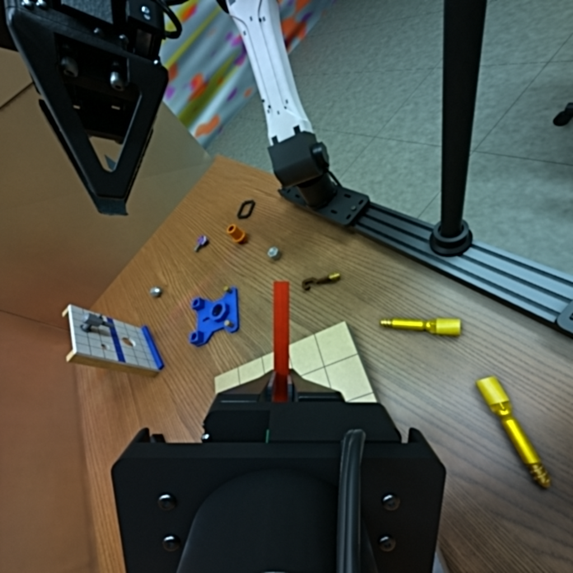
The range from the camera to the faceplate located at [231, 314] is 22 inches.
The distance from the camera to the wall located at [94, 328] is 21 inches.
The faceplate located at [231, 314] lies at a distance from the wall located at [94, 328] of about 11 inches.
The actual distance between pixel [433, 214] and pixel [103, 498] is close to 59 inches.
